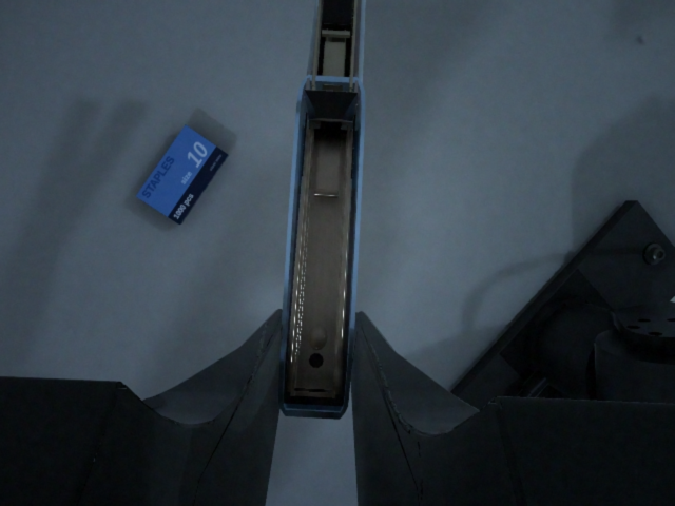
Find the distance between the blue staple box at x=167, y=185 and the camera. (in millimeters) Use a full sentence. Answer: The distance between the lens and the blue staple box at x=167, y=185 is 294 millimeters.
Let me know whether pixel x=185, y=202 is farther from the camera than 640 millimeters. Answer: Nope
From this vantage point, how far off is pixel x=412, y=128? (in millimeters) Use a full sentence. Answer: The camera's distance to pixel x=412, y=128 comes out to 335 millimeters.
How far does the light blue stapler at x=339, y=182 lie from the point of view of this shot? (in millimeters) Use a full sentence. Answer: The distance between the lens and the light blue stapler at x=339, y=182 is 146 millimeters.
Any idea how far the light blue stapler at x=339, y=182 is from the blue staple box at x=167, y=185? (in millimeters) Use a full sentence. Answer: The blue staple box at x=167, y=185 lies at a distance from the light blue stapler at x=339, y=182 of about 178 millimeters.
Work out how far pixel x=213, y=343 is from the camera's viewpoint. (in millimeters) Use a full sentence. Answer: Seen from the camera, pixel x=213, y=343 lies at a depth of 323 millimeters.
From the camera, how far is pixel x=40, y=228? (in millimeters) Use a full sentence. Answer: The depth of pixel x=40, y=228 is 296 millimeters.
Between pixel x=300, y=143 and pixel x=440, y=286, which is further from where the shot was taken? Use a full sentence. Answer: As for pixel x=440, y=286 and pixel x=300, y=143, the farther away is pixel x=440, y=286.
